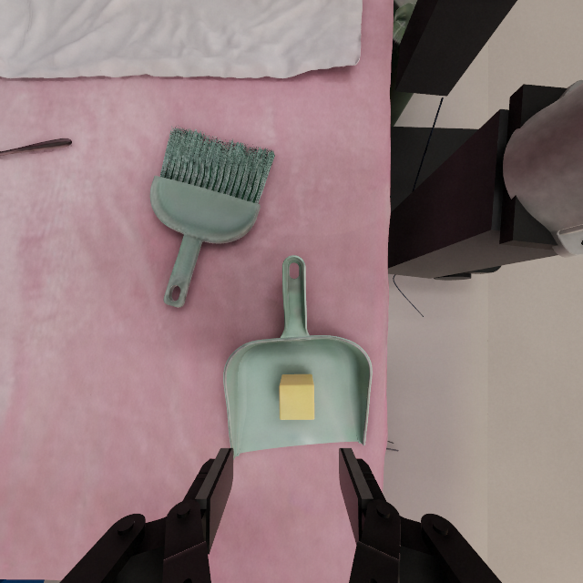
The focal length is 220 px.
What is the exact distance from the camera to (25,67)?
0.259 meters

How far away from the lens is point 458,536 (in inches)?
3.10

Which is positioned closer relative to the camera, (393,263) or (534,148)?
(534,148)

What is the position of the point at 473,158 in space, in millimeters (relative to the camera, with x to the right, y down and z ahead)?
(233, -170, 288)

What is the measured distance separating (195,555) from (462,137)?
3.913 ft

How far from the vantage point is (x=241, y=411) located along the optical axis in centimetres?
23.6

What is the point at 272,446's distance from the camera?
235mm

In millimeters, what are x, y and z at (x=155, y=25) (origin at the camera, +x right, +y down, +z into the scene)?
(-158, -308, 261)

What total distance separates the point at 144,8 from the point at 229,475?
1.557 ft

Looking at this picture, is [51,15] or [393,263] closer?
[51,15]

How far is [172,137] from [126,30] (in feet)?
0.473

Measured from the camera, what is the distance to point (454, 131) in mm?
827

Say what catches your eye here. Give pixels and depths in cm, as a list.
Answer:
- dustpan (333, 410): 23.6 cm
- metal spoon (25, 148): 25.5 cm
- yellow block (298, 405): 20.4 cm
- green brush (223, 196): 24.0 cm

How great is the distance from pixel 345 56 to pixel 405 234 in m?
0.305

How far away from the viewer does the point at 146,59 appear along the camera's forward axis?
25.4 cm

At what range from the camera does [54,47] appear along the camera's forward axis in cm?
25.9

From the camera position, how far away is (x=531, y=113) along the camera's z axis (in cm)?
23.8

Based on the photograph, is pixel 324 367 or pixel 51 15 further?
pixel 51 15
